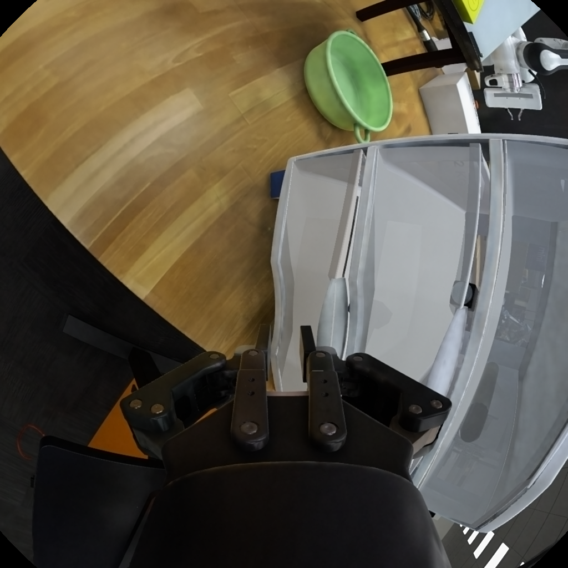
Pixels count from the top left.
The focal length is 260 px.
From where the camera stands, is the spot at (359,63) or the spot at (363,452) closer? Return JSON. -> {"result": "spot at (363,452)"}
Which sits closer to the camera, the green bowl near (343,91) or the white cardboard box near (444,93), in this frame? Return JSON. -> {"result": "green bowl"}
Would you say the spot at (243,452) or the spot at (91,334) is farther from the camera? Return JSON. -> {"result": "spot at (91,334)"}
